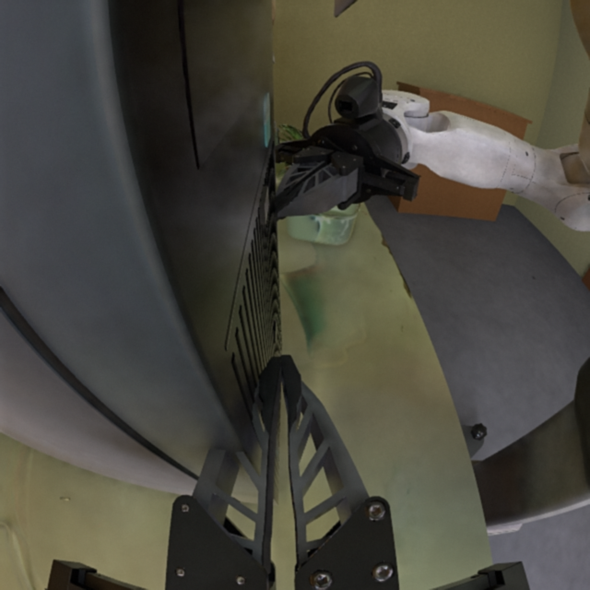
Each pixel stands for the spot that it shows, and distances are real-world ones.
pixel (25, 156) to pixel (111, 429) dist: 8.2 centimeters
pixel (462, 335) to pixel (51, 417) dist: 153.4 centimeters
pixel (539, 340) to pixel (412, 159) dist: 159.8 centimeters
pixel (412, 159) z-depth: 31.5 centimeters
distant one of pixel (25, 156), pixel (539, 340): pixel (539, 340)
